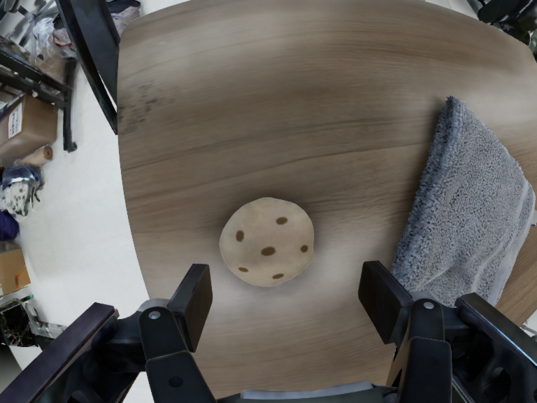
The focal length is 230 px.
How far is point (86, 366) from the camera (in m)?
0.044
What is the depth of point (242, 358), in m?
0.152
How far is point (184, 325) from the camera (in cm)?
6.8
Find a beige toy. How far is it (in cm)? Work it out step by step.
Location: (259, 259)
Endpoints: (225, 263), (311, 220)
Size in pixels = √((311 - 225)² + (263 - 220)²) = 96 px
Real size ≈ 5.3 cm
Distance from the camera = focal length · real size / size in pixels = 230 · 5.3 / 96 = 12.7 cm
